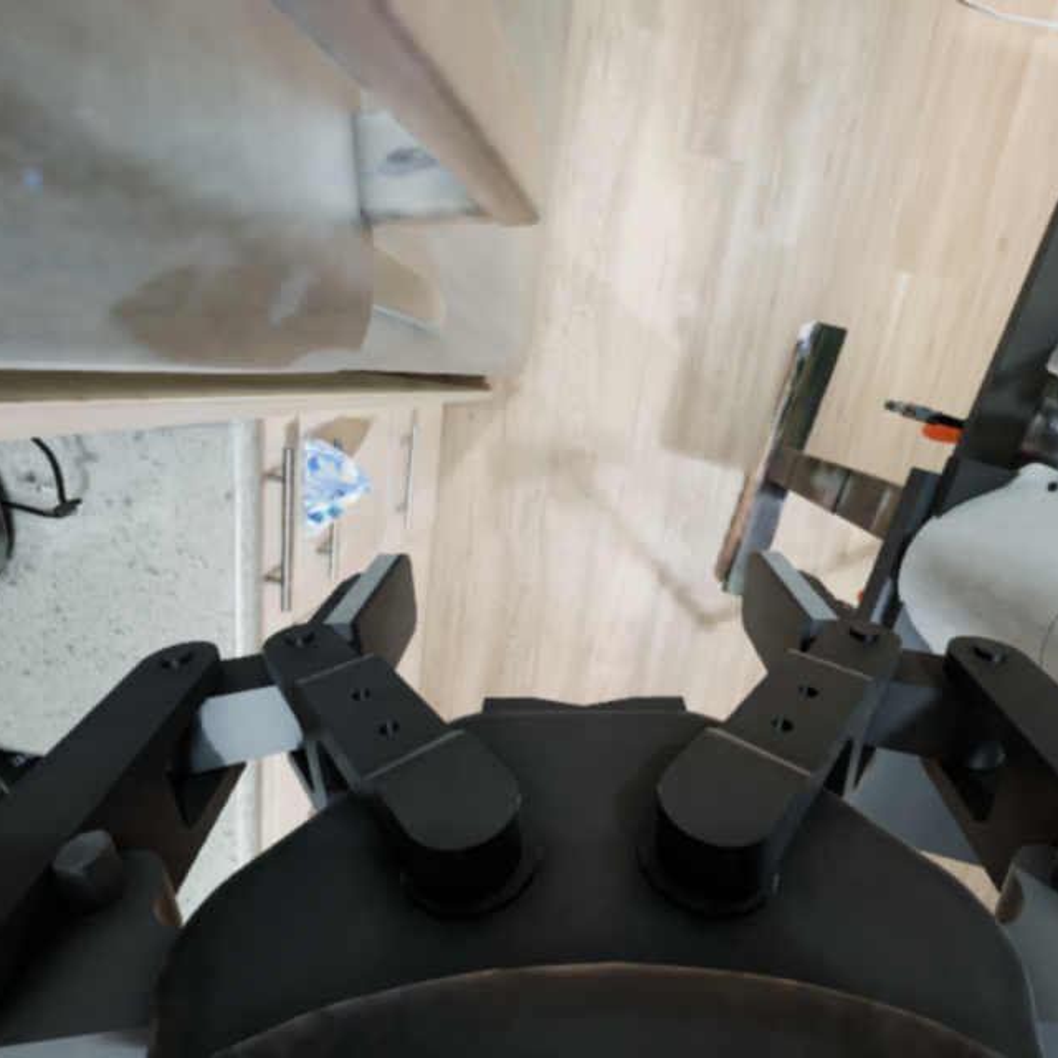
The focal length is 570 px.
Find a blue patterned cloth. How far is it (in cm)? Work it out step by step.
Pixel: (324, 470)
Edges: (306, 488), (371, 488)
Size in pixels = 371 − 306 = 65 px
Actual size ≈ 8.3 cm
Distance = focal length × actual size ÷ size in pixels = 570 × 8.3 ÷ 65 = 72.8 cm
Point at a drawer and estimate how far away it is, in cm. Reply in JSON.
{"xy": [420, 438], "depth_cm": 118.5}
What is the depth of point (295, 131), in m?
0.163
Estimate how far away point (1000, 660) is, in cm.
9.4
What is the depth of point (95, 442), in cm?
58.7
